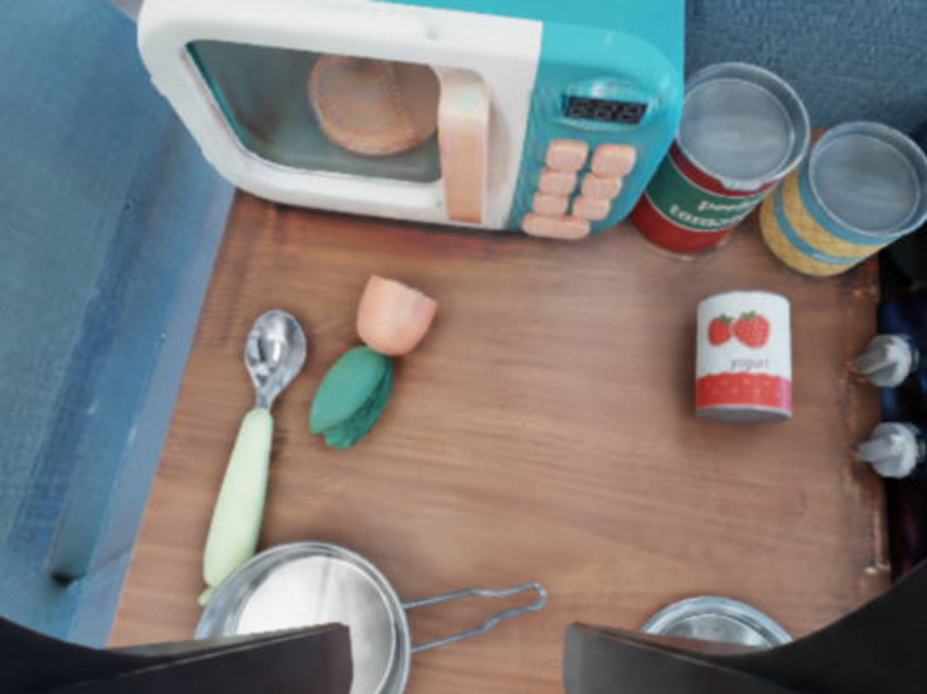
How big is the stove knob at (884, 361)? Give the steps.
Actual size ≈ 2.7 cm
Opposite edges: (869, 378), (903, 341)
Apparent size = √((903 - 869)² + (378 - 341)²) = 50 px
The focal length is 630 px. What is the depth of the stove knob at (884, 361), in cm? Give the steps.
Depth = focal length · actual size / apparent size = 630 · 2.7 / 50 = 34.0 cm
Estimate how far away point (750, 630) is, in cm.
31.9
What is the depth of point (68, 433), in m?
0.421
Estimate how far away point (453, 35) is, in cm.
22.5
